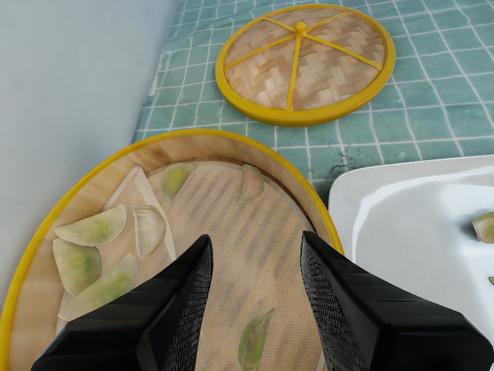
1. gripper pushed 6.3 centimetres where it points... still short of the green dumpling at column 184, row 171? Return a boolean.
True
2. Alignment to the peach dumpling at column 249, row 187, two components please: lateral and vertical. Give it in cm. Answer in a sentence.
The planar move that aligns the end effector with the peach dumpling at column 249, row 187 is 0.2 centimetres left and 0.4 centimetres up.
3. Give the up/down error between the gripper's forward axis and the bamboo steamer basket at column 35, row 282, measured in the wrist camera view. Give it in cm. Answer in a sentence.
To bring the jaws onto the bamboo steamer basket at column 35, row 282 vertically in the wrist view, the gripper should travel 6.7 centimetres down.
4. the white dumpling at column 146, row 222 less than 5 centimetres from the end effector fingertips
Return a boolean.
False
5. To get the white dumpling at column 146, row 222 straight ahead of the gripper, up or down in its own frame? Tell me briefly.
The gripper should go down.
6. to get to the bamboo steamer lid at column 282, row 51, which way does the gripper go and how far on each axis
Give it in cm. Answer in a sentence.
The fingertips will meet the bamboo steamer lid at column 282, row 51 after a gripper-frame move of 4.4 centimetres right, 15.1 centimetres up and 23.1 centimetres forward.
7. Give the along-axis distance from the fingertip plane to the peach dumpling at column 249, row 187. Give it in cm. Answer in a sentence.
The approach-axis offset between the TCP and the peach dumpling at column 249, row 187 is 8.7 centimetres.
